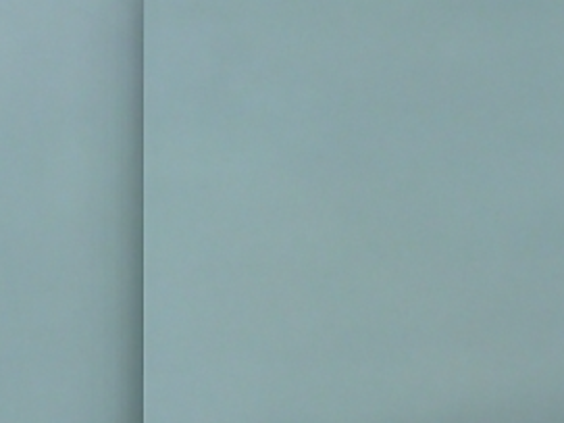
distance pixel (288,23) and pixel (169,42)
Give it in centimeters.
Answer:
2.5 cm
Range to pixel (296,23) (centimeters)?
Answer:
18.8 cm
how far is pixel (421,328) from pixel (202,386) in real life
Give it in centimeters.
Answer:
4.1 cm
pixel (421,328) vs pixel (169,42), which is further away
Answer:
pixel (169,42)
